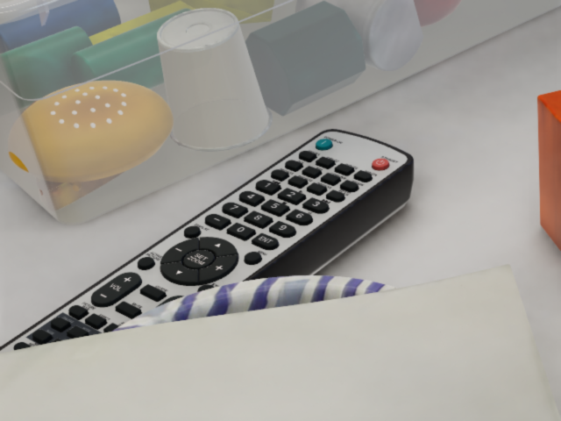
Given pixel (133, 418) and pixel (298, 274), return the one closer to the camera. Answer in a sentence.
For pixel (133, 418) versus pixel (298, 274), closer to the camera is pixel (133, 418).

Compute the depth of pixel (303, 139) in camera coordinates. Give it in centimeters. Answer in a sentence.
Pixel (303, 139) appears at a camera distance of 65.9 centimetres.

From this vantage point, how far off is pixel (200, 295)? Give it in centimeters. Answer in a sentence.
Measured from the camera, pixel (200, 295) is 50.3 centimetres away.

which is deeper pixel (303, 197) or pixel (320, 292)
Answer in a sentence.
Between pixel (303, 197) and pixel (320, 292), the object deeper in the scene is pixel (303, 197).

